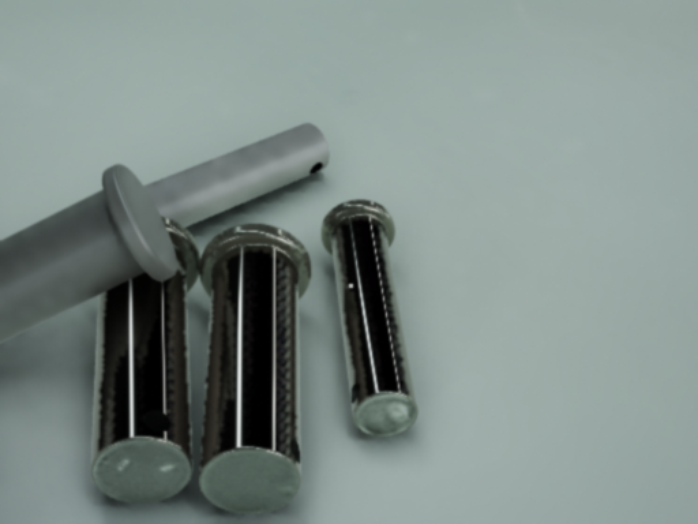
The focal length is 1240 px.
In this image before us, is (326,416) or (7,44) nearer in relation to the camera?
(326,416)

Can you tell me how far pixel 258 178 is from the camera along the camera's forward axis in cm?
32.2

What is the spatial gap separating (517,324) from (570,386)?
23 mm

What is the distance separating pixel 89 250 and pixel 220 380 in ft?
0.126

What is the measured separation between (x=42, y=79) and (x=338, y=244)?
0.138 metres

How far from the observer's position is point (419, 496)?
0.250 metres

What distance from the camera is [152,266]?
10.05 inches

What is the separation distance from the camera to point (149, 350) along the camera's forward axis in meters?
0.252

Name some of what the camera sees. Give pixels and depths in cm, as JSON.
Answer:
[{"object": "thick pin", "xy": [124, 243], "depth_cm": 25.5}, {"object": "silver metal pin", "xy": [364, 238], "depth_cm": 29.2}, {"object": "thin pin", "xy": [307, 156], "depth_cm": 33.1}]

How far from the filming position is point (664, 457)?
25.9cm

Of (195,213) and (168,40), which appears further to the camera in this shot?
(168,40)

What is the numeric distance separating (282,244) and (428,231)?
56mm

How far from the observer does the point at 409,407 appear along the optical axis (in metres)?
0.257

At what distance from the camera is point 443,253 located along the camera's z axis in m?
0.315

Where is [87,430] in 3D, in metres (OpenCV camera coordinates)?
(-0.055, 0.036, 0.264)

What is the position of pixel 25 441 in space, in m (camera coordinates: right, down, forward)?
(-0.068, 0.038, 0.261)

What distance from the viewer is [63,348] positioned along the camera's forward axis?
11.19 inches

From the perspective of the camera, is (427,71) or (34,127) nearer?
(34,127)
